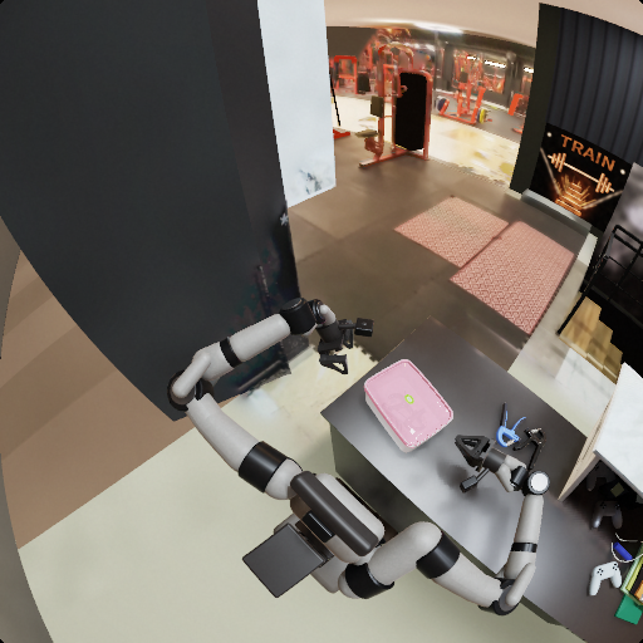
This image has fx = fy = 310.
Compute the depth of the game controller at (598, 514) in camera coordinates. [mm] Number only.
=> 595
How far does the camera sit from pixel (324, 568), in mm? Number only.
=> 1183
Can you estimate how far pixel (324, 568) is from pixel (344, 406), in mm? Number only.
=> 934
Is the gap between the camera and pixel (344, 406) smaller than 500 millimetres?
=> nope
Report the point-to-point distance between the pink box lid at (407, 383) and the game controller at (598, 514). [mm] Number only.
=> 863
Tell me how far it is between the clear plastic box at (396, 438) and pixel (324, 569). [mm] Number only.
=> 924
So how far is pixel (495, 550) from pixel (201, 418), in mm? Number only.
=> 903
